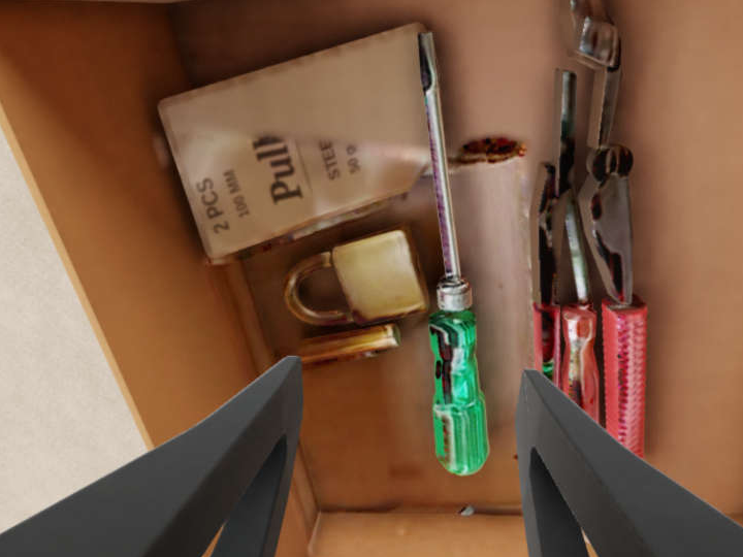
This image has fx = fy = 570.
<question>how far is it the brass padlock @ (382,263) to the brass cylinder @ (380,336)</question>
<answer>0.037 m.</answer>
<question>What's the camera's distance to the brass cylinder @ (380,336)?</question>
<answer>0.236 m.</answer>
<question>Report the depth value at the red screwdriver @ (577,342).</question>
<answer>0.224 m.</answer>
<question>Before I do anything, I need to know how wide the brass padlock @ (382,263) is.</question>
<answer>0.035 m.</answer>
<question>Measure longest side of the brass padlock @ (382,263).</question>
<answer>0.059 m.</answer>
